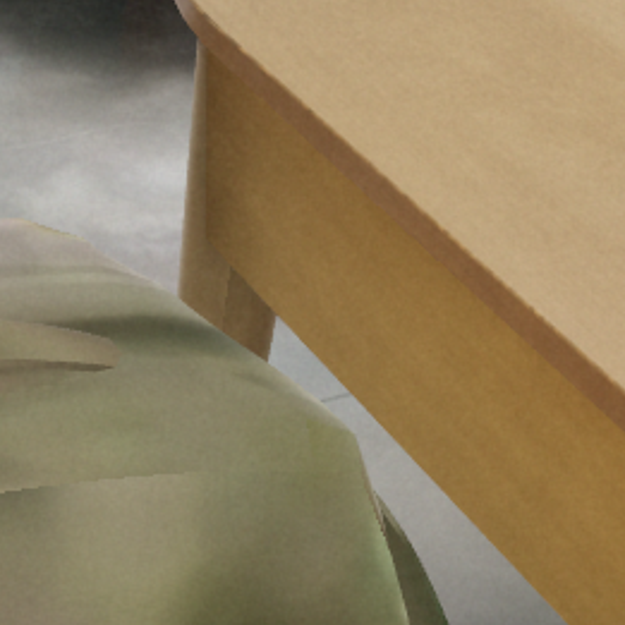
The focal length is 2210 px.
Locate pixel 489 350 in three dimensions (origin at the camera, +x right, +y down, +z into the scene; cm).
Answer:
(5.8, 1.3, 72.5)

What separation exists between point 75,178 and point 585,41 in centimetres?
86.5

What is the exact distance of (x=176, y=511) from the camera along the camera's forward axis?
347 mm

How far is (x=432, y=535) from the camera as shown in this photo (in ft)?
4.16

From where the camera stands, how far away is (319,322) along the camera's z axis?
839 mm

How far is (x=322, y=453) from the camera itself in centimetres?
36.7

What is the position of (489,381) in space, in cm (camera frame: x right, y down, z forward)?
(5.8, 2.3, 73.0)

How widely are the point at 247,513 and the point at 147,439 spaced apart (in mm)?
21

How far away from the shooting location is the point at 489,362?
72.7 cm

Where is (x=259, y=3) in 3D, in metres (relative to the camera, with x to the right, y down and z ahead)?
(-0.019, -0.112, 0.806)

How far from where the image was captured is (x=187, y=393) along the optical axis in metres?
0.37

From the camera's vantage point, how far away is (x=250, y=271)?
34.92 inches

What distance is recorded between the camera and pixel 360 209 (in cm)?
78.6

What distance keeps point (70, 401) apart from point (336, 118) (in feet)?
1.26

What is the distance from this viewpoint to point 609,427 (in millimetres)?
669

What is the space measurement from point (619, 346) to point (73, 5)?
1297mm
